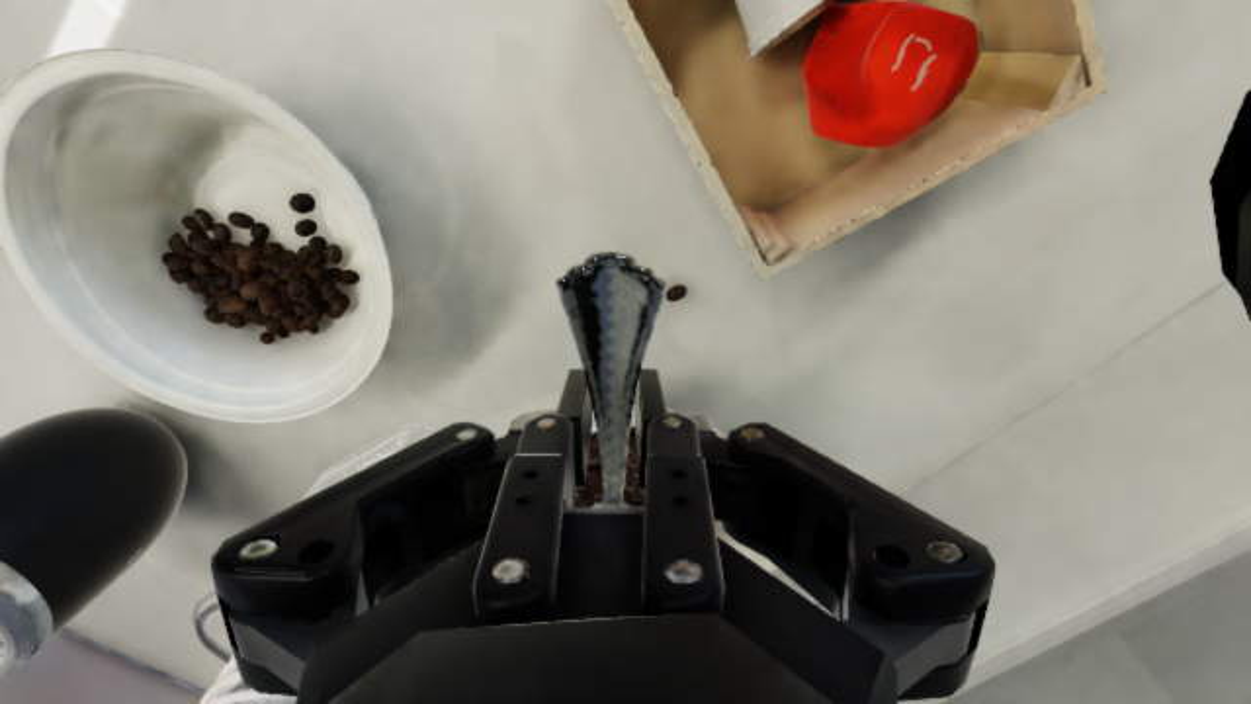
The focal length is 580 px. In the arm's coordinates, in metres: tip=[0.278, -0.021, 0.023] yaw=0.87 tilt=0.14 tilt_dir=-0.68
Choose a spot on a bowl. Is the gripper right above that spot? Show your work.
Bowl: pixel (88, 255)
Going straight down, the gripper lands at: (617, 269)
Error right in the image ≈ -0.230 m
Error up in the image ≈ 0.019 m
Image right, in the arm's axes = (cos(yaw), sin(yaw)) = (cos(0.87), sin(0.87)) = (0.645, 0.764)
Image up, in the arm's axes = (-sin(yaw), cos(yaw)) = (-0.764, 0.645)
Move = error right · image right + error up · image up = -0.230 · (0.645, 0.764) + 0.019 · (-0.764, 0.645) = (-0.163, -0.163) m
New position = tip + move = (0.278, -0.021) + (-0.163, -0.163) = (0.115, -0.184) m
Distance to move = √((-0.163)² + (-0.163)²) = 0.231 m
Lined up (within 0.02 m)? 0.231 ≥ 0.02, so no
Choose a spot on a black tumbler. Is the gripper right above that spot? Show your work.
Black tumbler: pixel (133, 478)
Going straight down, the gripper lands at: (617, 269)
Error right in the image ≈ -0.245 m
Error up in the image ≈ -0.094 m
Image right, in the arm's axes = (cos(yaw), sin(yaw)) = (cos(0.87), sin(0.87)) = (0.645, 0.764)
Image up, in the arm's axes = (-sin(yaw), cos(yaw)) = (-0.764, 0.645)
Move = error right · image right + error up · image up = -0.245 · (0.645, 0.764) + (-0.094) · (-0.764, 0.645) = (-0.086, -0.248) m
New position = tip + move = (0.278, -0.021) + (-0.086, -0.248) = (0.192, -0.269) m
Distance to move = √((-0.086)² + (-0.248)²) = 0.262 m
Lined up (within 0.02 m)? 0.262 ≥ 0.02, so no
